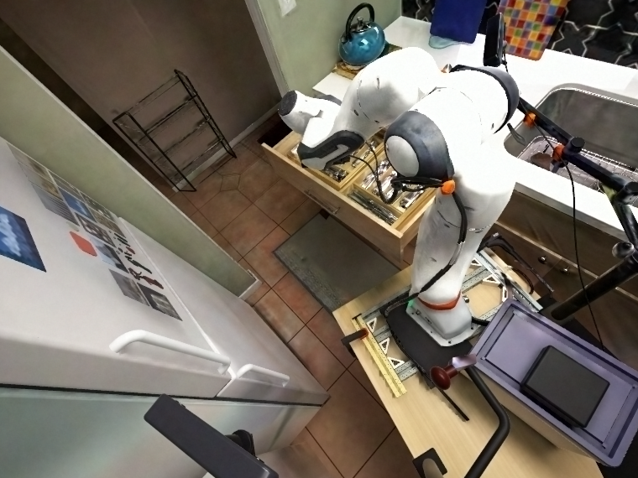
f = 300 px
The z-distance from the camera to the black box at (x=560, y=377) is 62.0 centimetres.
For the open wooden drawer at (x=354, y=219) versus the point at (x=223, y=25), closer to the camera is the open wooden drawer at (x=354, y=219).
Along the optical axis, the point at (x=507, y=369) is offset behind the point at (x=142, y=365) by 23.0 centimetres.
